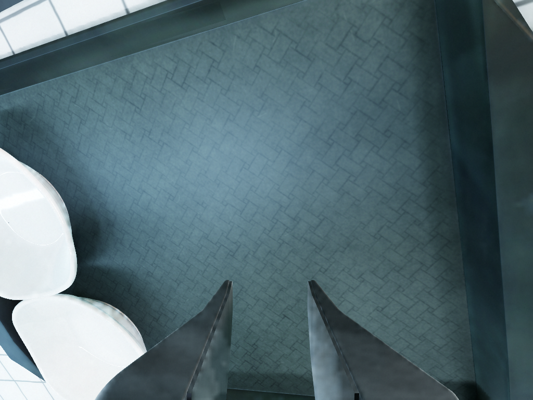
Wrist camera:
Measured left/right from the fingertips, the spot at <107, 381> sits 6 in left.
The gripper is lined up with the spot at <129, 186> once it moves 4 in left and 1 in up.
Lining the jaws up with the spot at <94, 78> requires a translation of 4 in left and 4 in up.
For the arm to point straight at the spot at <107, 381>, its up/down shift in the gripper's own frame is 6 in down.
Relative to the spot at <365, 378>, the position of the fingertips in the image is higher.
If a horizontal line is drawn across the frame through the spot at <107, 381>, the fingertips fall above it.
